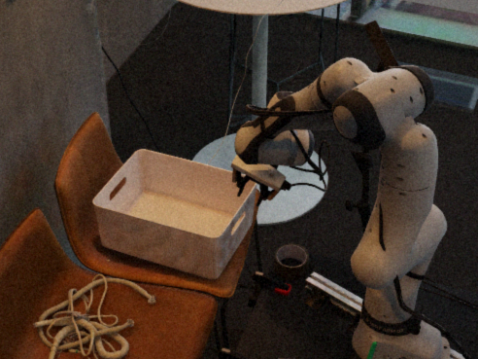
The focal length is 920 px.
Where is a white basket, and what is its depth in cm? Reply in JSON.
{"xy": [202, 232], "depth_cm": 262.1}
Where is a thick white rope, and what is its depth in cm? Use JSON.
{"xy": [105, 353], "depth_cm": 231.8}
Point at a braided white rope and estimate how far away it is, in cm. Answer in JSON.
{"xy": [145, 294], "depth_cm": 243.6}
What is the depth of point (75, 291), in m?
2.452
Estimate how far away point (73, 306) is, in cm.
244.4
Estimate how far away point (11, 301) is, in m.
2.249
